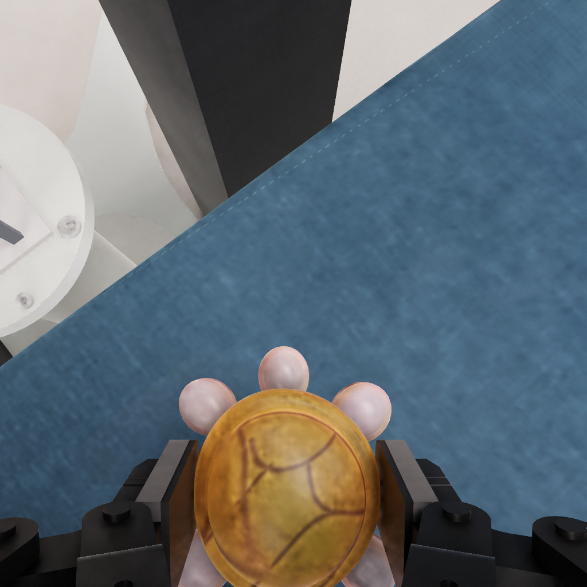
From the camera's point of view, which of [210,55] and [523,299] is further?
[210,55]

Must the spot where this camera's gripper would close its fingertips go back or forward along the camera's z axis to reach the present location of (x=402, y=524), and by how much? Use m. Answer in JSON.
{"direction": "back", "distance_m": 0.031}

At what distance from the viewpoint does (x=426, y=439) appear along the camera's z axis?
23.6 cm

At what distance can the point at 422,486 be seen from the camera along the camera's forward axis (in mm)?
122

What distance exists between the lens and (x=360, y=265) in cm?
24.7

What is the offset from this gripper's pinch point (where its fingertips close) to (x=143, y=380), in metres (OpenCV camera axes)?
(-0.059, -0.012, 0.091)

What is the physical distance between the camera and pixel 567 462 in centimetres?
23.5

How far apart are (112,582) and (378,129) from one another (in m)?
0.218

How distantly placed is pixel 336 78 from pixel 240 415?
0.462 metres

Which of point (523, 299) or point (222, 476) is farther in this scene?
point (523, 299)

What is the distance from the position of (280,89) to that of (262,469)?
0.404m

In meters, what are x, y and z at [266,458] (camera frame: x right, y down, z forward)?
(-0.006, 0.037, 0.134)

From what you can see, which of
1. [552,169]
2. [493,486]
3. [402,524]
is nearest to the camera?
[402,524]

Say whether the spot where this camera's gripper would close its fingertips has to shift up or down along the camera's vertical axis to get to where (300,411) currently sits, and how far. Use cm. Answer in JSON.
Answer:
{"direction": "up", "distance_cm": 1.9}

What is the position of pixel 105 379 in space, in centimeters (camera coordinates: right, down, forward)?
(-7.6, 3.5, 23.9)

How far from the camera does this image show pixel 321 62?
49.1 cm

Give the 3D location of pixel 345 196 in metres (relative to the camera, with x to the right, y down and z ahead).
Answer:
(0.022, -0.041, 0.252)

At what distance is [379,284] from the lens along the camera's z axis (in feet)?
0.807

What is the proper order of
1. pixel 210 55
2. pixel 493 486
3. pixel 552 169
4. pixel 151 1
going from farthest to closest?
pixel 210 55 > pixel 151 1 > pixel 552 169 > pixel 493 486

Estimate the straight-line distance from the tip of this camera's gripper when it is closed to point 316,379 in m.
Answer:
0.093

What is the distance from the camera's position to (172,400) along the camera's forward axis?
237mm

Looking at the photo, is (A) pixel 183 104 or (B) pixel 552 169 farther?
(A) pixel 183 104

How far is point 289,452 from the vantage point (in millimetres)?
134

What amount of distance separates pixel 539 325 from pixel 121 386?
0.564 ft

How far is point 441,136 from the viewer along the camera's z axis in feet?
0.842

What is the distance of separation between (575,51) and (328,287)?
154mm

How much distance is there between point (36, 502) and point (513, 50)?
276 millimetres
